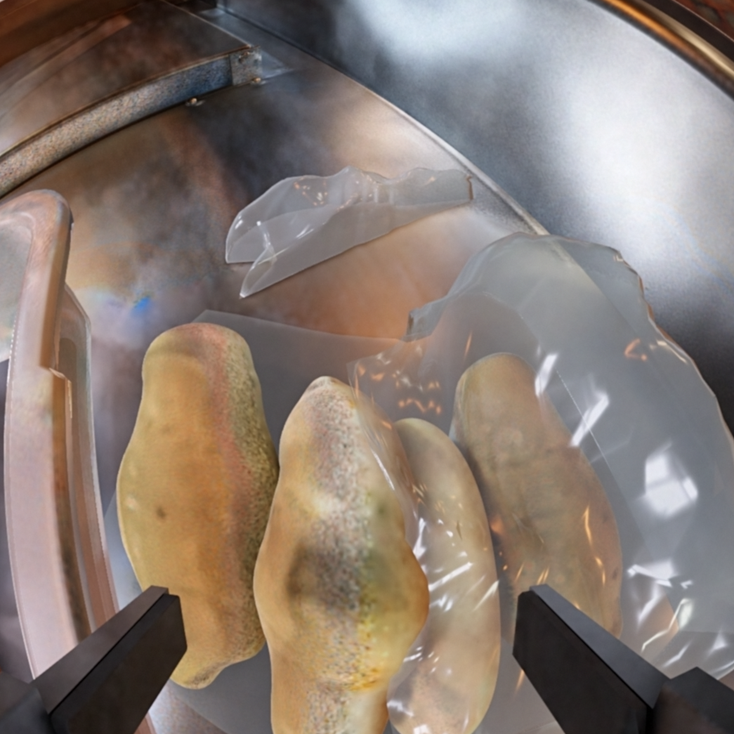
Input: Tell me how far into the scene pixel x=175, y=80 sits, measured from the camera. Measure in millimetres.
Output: about 269 mm
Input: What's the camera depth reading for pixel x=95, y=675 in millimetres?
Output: about 36 mm
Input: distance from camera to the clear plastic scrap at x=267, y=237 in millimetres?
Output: about 196 mm
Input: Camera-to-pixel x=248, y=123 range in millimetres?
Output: about 276 mm
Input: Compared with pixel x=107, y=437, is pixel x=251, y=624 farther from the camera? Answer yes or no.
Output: no
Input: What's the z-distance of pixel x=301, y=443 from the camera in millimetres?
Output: about 125 mm
